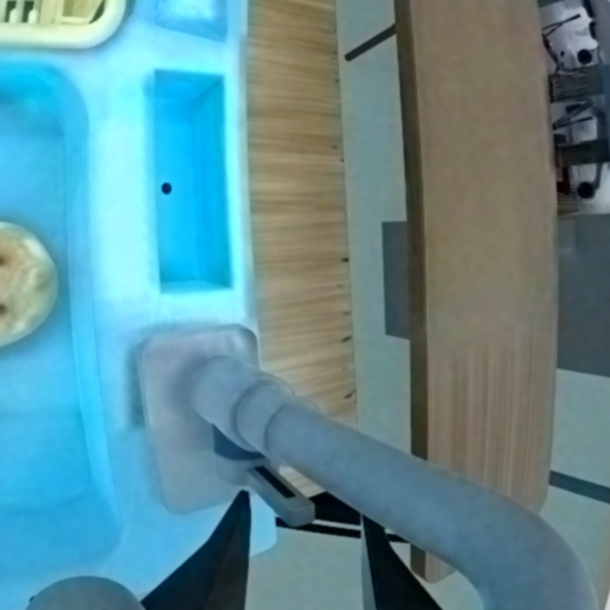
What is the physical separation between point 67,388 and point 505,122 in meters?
0.292

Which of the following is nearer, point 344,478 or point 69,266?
point 344,478

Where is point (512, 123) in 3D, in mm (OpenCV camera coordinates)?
(130, -113, 289)

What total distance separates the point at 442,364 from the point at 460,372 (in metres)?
0.017

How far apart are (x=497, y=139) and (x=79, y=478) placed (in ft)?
1.004

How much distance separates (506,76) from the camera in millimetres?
283

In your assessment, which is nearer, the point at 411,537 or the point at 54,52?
the point at 411,537

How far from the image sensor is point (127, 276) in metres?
0.191

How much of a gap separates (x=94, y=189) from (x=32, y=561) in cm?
16.4

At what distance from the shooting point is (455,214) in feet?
0.874

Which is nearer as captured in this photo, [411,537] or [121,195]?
[411,537]

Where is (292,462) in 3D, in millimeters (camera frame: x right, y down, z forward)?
(-4, 45, 142)

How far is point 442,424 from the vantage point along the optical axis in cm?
27.8

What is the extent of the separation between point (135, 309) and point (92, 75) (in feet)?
0.305

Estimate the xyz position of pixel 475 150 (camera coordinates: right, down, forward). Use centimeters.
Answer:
(9.8, -8.7, 27.1)

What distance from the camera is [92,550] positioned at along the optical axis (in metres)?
0.201

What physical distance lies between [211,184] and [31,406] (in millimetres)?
141

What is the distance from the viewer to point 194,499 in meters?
0.206

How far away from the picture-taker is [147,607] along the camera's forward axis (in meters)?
0.108

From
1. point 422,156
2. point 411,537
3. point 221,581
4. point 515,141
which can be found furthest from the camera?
point 515,141

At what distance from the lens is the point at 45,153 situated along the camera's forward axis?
0.712 ft

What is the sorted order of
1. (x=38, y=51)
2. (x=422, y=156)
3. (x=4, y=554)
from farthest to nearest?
(x=422, y=156) > (x=4, y=554) > (x=38, y=51)

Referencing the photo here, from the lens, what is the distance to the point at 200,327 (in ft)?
0.688
